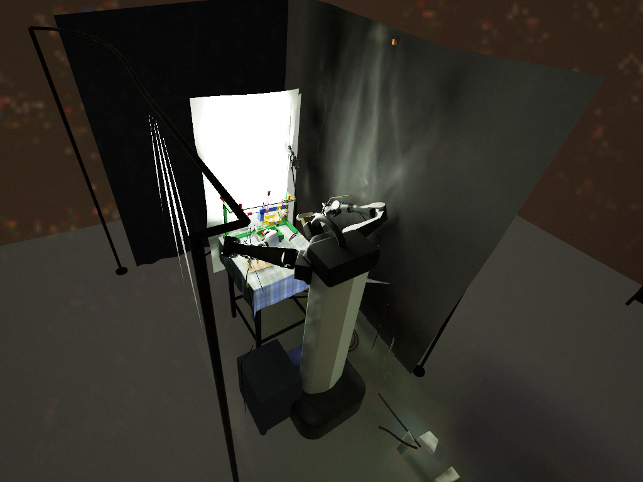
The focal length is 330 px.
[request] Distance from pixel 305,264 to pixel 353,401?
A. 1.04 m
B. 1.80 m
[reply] A
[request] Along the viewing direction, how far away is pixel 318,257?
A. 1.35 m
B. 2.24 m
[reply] A
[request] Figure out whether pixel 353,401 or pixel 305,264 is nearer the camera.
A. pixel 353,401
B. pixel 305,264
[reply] B
